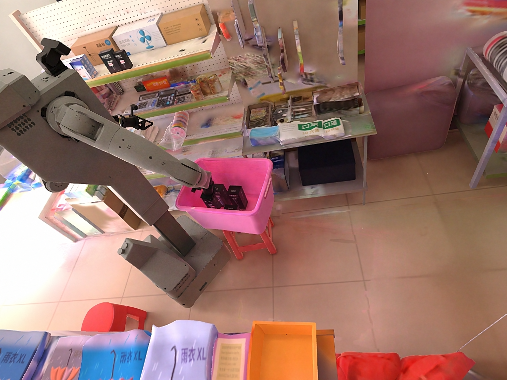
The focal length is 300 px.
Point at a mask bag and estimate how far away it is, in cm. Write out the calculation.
Pixel: (311, 130)
Endpoints: (279, 134), (323, 128)
Apparent size = sqrt((323 - 279)**2 + (134 - 128)**2) = 44 px
Physical size ~ 25.8 cm
Distance = focal length * physical size / apparent size = 300 * 25.8 / 44 = 175.9 cm
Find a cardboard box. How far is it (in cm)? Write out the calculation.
Pixel: (192, 18)
Endpoints: (162, 31), (208, 18)
Apparent size = sqrt((208 - 162)**2 + (31 - 18)**2) = 48 px
Physical size ~ 28.5 cm
Distance = focal length * physical size / apparent size = 300 * 28.5 / 48 = 178.1 cm
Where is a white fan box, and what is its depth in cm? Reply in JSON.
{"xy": [149, 28], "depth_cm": 172.5}
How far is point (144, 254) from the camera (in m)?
1.84
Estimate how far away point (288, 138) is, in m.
1.78
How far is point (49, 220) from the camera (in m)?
2.62
